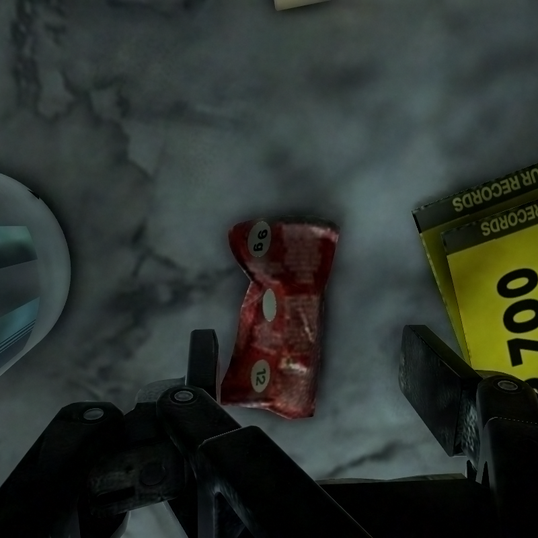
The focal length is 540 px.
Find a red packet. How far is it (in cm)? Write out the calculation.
Position in the image: (300, 249)
Opposite edges: (259, 408), (286, 215)
Apparent size = √((286 - 259)² + (408 - 215)²) = 195 px
Real size ≈ 6.2 cm
Distance from the camera = focal length · real size / apparent size = 540 · 6.2 / 195 = 17.2 cm
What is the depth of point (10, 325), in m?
0.129
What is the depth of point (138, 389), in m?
0.185
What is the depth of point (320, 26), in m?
0.168
